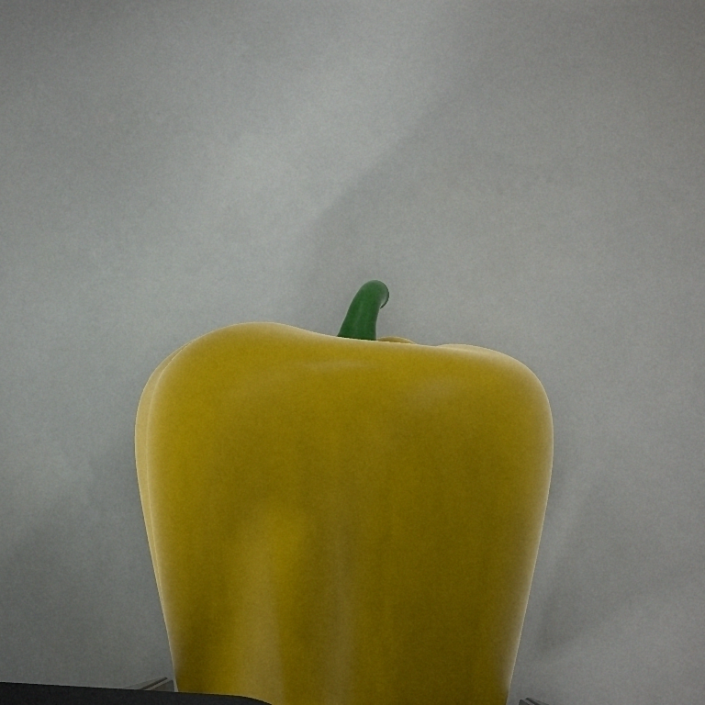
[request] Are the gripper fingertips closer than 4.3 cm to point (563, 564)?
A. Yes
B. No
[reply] B.
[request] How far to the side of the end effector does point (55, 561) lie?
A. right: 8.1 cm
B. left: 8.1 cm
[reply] B.
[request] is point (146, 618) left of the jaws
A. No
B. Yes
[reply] B.
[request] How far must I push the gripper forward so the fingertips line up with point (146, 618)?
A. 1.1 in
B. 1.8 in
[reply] A.
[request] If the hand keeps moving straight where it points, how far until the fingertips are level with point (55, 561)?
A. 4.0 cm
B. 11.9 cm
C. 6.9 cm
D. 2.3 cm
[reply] A.
